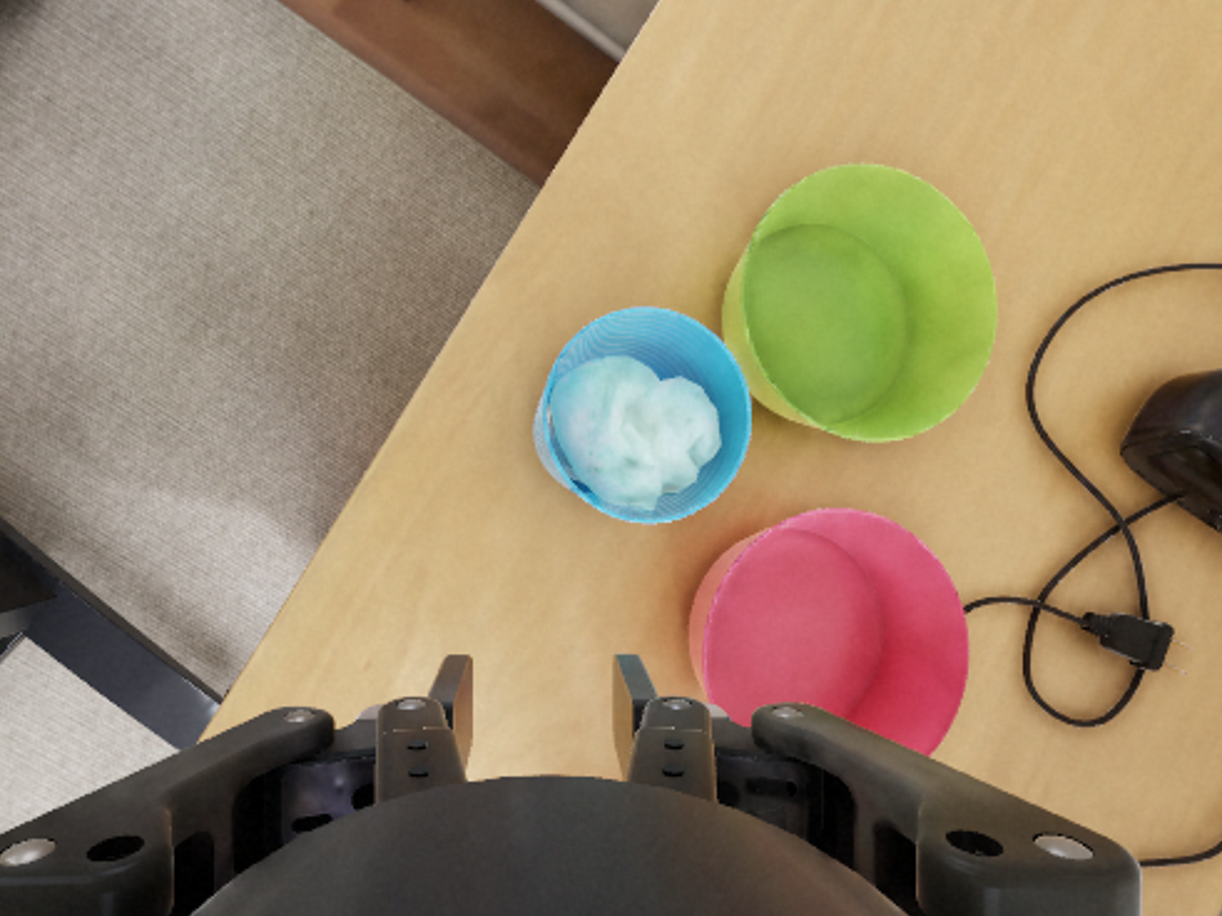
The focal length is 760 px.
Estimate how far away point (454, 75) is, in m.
1.101
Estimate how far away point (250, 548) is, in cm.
101.6
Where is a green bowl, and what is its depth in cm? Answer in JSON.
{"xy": [839, 304], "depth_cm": 36.6}
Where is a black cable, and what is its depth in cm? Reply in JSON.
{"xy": [1151, 640], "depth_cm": 36.6}
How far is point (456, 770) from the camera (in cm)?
10.0
